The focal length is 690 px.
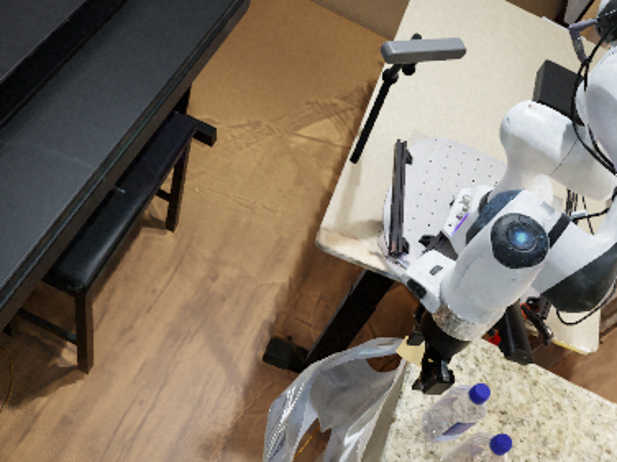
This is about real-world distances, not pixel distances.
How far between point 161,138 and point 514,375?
1117 mm

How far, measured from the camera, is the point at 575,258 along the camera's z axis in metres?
0.82

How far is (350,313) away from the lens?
1.80m

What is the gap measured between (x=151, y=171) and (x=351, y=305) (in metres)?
0.63

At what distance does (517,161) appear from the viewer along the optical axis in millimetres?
1293

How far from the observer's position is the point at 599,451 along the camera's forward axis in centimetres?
130.0

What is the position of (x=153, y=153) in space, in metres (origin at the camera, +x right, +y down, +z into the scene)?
(-0.413, -0.207, 1.864)

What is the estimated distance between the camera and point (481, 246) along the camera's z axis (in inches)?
30.58

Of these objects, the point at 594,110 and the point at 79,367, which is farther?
the point at 79,367

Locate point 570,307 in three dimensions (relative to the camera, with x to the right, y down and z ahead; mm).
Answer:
(321, 94, 832)

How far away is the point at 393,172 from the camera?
165.7 cm

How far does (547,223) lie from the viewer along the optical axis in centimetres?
83.4

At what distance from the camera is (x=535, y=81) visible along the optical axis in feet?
6.72

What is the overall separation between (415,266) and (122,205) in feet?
3.42

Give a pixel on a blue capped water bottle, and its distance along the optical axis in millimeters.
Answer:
(448, 415), 1136 millimeters

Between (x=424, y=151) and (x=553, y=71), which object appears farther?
(x=553, y=71)

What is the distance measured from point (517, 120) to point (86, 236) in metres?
1.03
